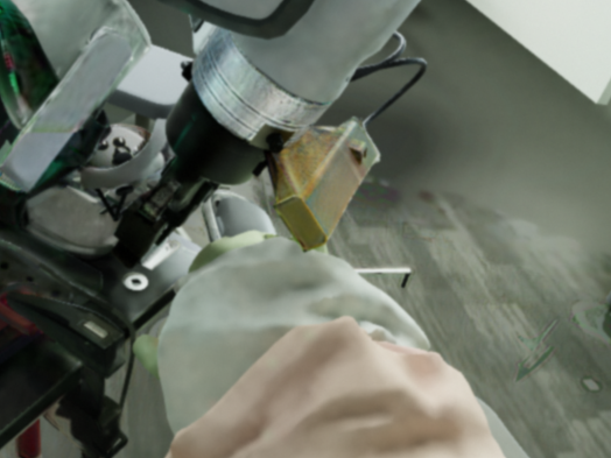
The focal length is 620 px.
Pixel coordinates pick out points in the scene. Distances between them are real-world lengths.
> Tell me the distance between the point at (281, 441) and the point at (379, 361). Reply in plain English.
Looks like 2.5 inches.
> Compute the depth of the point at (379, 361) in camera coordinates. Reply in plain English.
The camera is 12.3 inches from the point at (379, 361).
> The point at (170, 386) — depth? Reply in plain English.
The camera is 15.2 inches from the point at (170, 386).
